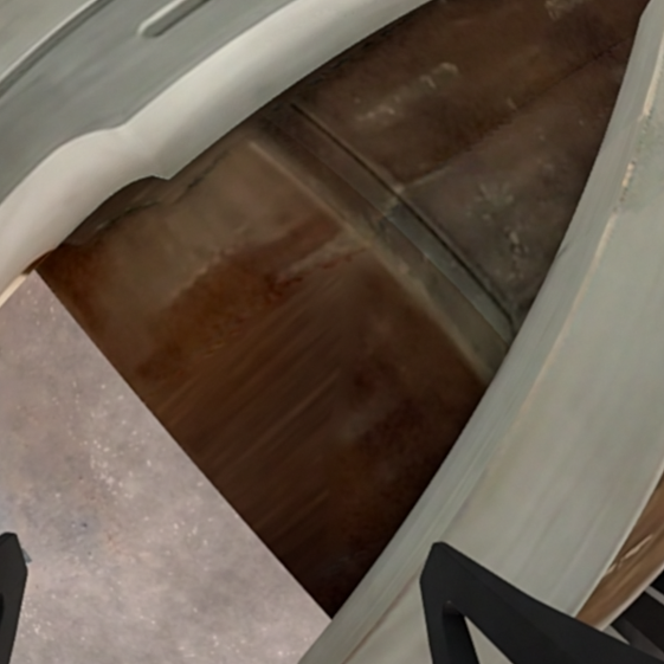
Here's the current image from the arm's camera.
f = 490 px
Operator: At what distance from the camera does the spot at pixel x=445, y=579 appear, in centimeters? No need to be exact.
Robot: 10 centimeters
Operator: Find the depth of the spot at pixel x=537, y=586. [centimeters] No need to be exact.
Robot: 15 centimeters
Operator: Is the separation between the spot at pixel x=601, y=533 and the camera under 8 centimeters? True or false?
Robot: false
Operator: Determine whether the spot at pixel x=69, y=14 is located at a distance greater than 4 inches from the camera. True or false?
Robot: true
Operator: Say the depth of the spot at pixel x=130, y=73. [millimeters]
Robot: 176 millimeters
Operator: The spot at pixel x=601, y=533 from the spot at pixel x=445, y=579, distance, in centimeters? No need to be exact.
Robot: 9 centimeters
